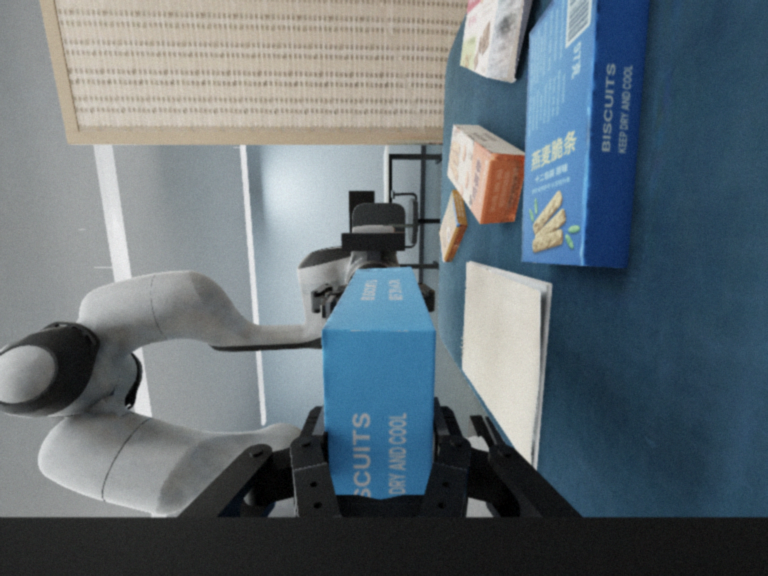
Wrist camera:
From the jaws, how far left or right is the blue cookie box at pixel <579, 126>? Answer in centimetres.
right: 14.0

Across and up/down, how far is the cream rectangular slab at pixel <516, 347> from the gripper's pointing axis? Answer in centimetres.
right: 16.5, down: 4.7

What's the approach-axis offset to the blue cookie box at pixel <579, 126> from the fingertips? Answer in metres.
0.089

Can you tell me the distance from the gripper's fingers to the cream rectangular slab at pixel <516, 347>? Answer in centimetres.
28.7

